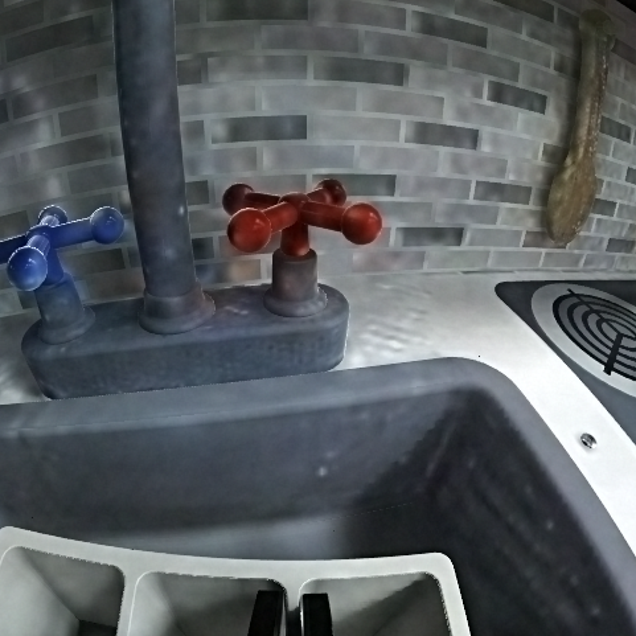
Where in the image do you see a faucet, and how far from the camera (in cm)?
(146, 83), 9.1 cm

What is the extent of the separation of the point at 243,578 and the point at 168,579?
0.02 m

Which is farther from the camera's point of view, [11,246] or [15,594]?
[11,246]

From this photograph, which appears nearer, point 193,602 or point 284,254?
point 193,602

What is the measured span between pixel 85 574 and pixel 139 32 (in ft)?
0.50

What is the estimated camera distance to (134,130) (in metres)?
0.10

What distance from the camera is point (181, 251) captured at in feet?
0.40

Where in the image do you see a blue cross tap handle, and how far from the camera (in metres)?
(25, 271), 0.089 metres

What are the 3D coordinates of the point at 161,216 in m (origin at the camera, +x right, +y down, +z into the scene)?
(-0.046, -0.031, 0.112)

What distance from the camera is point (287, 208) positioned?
0.400ft

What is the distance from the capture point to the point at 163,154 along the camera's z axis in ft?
0.34

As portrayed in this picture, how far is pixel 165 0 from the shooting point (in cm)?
8.1

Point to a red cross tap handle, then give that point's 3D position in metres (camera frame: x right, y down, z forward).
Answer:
[296, 216], at (-0.006, -0.032, 0.125)

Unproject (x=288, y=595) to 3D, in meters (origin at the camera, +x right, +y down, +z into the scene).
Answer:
(-0.007, 0.070, 0.085)

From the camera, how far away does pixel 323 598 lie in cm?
8.4

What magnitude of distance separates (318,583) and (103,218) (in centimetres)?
12.8

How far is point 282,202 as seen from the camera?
124 millimetres

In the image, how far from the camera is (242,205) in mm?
136

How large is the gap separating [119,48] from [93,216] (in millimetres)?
56
